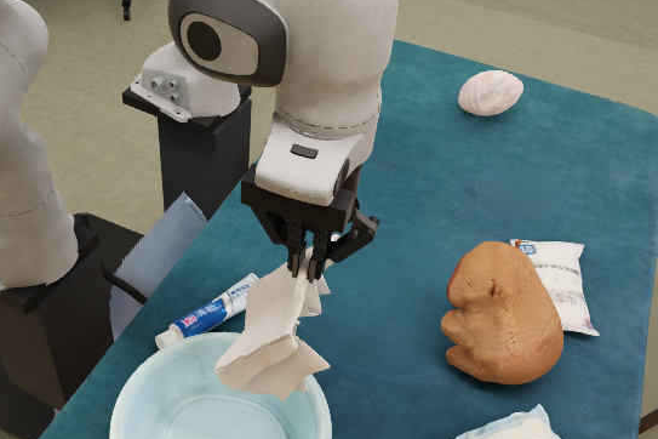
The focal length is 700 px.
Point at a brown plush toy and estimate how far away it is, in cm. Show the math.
Position in the image: (514, 337)
Edges: (498, 241), (504, 384)
Span in the image = √((504 - 498)² + (384 - 241)²) = 143 px
True span ≈ 19.6 cm
Distance from the camera = focal length × true span / span in the image = 700 × 19.6 / 143 = 95.9 cm
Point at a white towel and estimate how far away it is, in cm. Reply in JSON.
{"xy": [267, 369], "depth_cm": 74.2}
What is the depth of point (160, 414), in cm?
91.5
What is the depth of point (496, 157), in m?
1.353
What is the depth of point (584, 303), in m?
1.068
